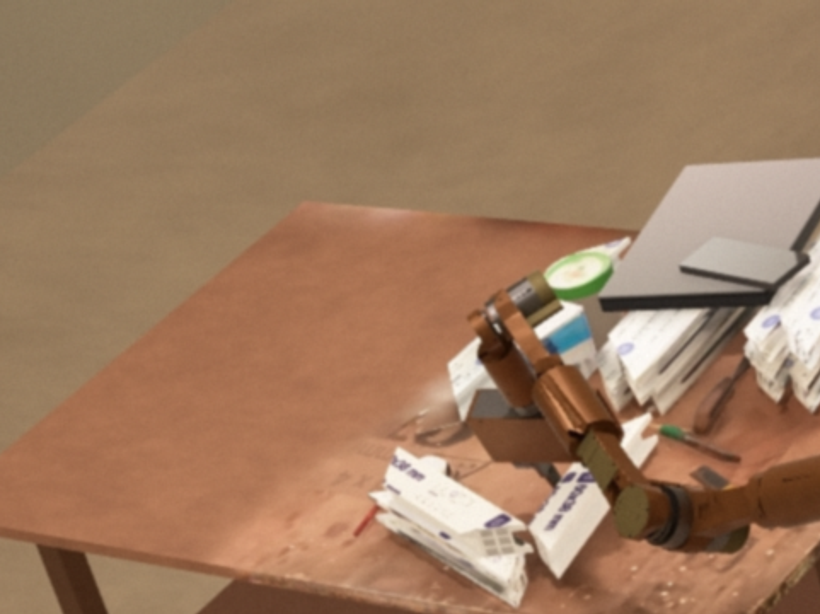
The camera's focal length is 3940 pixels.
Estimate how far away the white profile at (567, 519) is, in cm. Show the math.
Actual size: about 6.6 cm
Opposite edges: (544, 502), (589, 535)
Size in the image = sqrt((589 - 544)^2 + (535 - 502)^2) = 56 px
Depth = focal length * actual size / size in the image = 3940 * 6.6 / 56 = 464.4 cm
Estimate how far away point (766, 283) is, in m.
4.63
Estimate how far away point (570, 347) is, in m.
4.75
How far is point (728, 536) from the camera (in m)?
4.11
